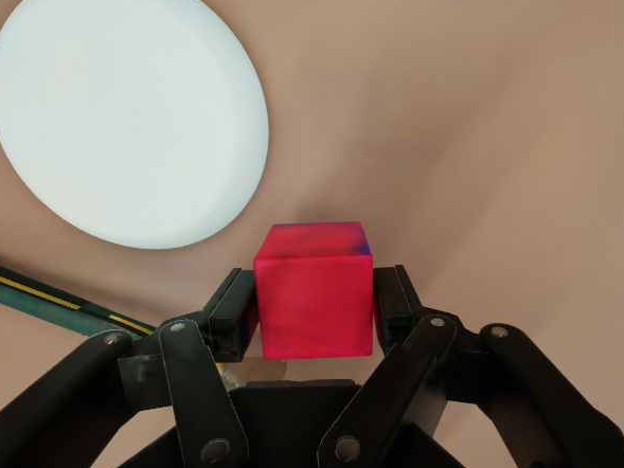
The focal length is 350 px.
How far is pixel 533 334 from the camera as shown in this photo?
0.906 ft

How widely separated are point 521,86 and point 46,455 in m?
0.28

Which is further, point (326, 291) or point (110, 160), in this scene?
point (110, 160)

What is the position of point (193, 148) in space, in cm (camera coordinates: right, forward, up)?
(-7.4, 22.9, 5.5)

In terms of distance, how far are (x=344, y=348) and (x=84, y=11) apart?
23.6 cm

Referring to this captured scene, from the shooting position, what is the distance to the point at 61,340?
1.042 ft

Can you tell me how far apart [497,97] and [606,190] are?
0.11 metres

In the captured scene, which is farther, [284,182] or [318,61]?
[284,182]

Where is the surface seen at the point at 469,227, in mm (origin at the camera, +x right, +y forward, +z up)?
(120, 252, 5)

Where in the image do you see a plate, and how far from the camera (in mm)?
[70,69], 221 mm

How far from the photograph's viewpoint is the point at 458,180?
24.2cm

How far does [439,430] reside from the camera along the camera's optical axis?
31.6 centimetres

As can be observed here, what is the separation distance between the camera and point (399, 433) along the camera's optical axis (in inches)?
2.92

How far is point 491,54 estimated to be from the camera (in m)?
0.21

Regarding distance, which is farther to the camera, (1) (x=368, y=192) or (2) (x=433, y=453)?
(1) (x=368, y=192)

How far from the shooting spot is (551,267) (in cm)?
25.6

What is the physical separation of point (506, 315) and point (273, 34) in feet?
0.89

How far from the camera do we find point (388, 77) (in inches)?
8.88

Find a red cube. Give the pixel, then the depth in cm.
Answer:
(295, 312), 15.0 cm
